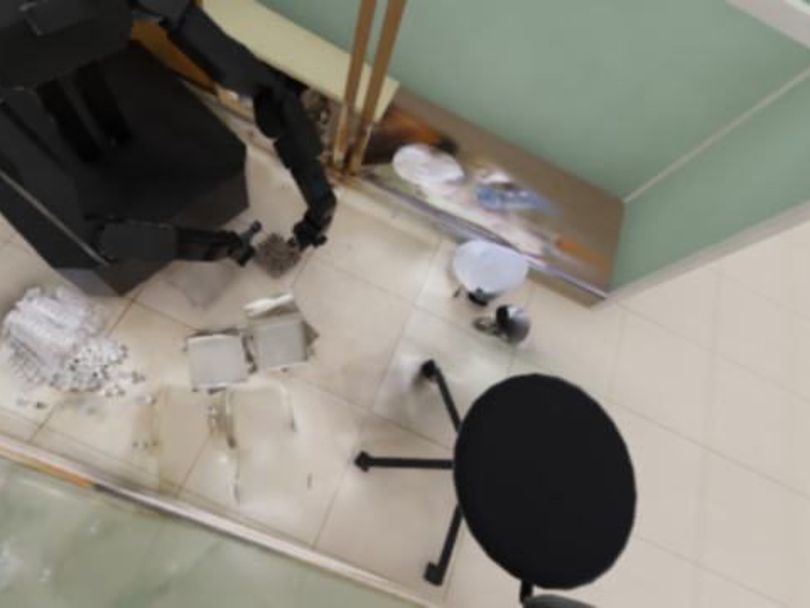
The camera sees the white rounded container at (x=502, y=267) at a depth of 136 cm.
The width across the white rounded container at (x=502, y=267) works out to 23 cm.
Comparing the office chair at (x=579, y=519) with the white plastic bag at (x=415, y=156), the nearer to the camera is the office chair.
